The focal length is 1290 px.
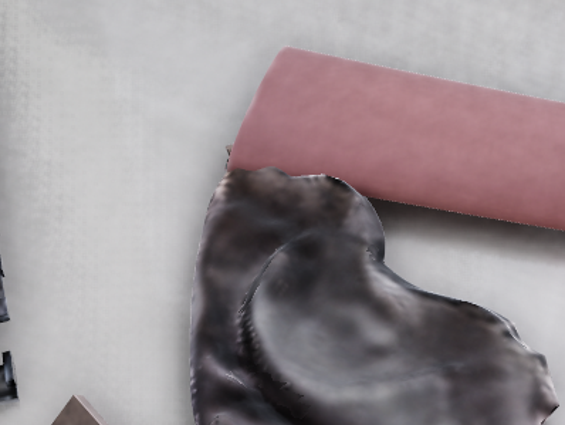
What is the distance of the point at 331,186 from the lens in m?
0.318

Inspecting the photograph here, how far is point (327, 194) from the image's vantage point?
318 mm

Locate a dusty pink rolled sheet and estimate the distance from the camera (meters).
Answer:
(396,144), 0.324 meters

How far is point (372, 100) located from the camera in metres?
0.333

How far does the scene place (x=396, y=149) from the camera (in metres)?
0.323

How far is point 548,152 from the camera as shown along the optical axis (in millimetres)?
321

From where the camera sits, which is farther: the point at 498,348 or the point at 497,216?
the point at 497,216

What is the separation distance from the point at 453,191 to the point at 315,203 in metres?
0.034

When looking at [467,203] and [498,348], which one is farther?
[467,203]

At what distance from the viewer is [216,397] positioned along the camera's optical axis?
285 millimetres

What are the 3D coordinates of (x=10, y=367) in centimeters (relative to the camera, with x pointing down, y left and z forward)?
(3.5, 6.1, 29.8)

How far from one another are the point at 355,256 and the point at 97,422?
71mm

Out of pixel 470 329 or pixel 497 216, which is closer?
pixel 470 329

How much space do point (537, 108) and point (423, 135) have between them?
0.032 metres

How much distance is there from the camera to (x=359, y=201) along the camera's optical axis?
314 millimetres

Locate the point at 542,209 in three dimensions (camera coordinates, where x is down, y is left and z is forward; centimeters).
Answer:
(-0.1, -6.4, 31.2)

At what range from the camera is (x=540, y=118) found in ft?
1.079

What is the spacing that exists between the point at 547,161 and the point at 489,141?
16 mm
